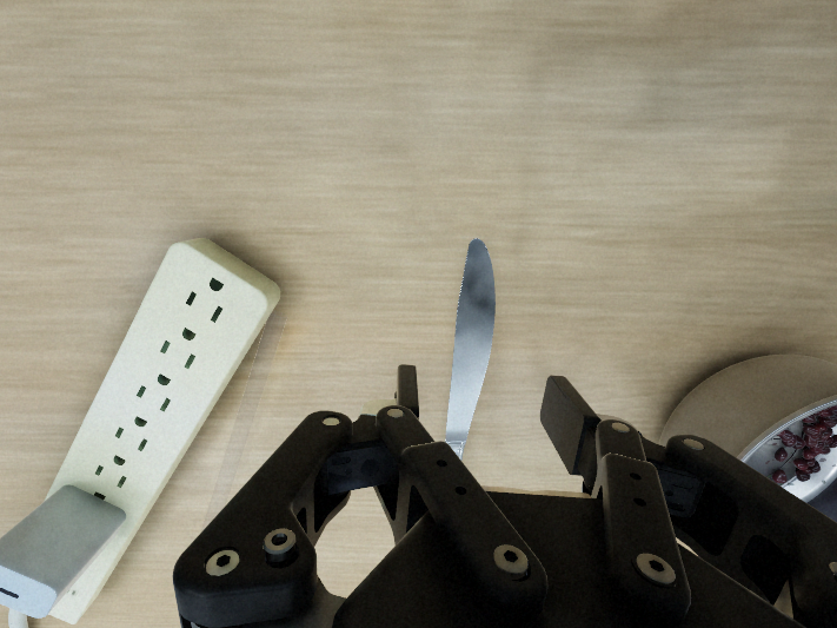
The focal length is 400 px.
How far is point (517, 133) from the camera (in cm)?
17.9
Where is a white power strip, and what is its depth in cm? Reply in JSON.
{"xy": [177, 348], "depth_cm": 19.2}
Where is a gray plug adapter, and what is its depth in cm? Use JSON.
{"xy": [74, 524], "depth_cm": 20.4}
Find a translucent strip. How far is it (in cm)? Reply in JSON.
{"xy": [252, 402], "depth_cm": 21.9}
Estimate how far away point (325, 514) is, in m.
0.110
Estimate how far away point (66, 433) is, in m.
0.234
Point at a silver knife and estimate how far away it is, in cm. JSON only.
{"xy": [467, 325], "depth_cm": 20.8}
